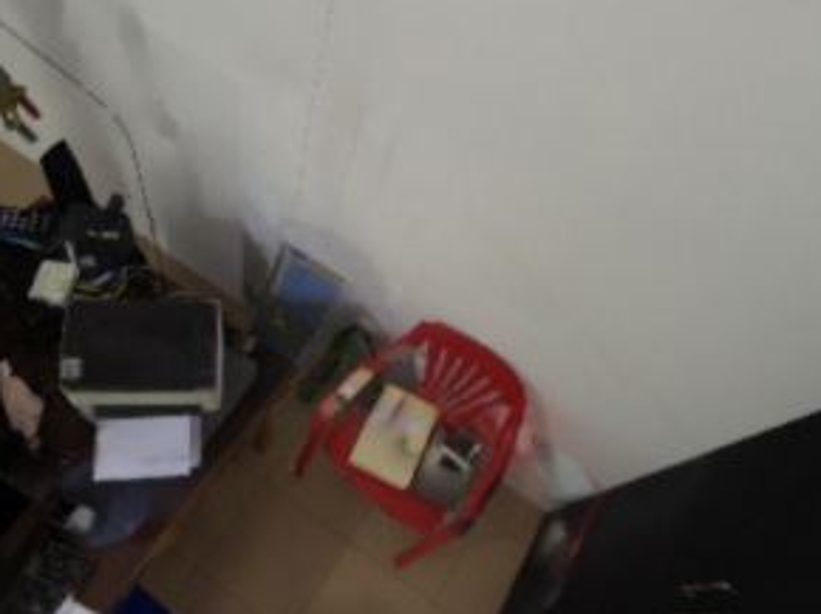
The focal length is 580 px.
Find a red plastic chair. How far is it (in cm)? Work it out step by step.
Location: (400, 445)
Opposite edges: (368, 496), (495, 354)
Apparent size = sqrt((495 - 368)**2 + (496 - 354)**2) = 191 px
Physical size ~ 62.0 cm
Distance = focal length * physical size / apparent size = 580 * 62.0 / 191 = 188.3 cm
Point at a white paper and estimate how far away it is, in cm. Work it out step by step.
Location: (128, 456)
Opposite edges: (96, 448), (189, 448)
Apparent size = 189 - 96 = 93 px
Physical size ~ 22.0 cm
Distance = focal length * physical size / apparent size = 580 * 22.0 / 93 = 137.2 cm
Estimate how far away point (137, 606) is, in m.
1.636
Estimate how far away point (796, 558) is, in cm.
107.2
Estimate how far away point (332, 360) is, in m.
2.261
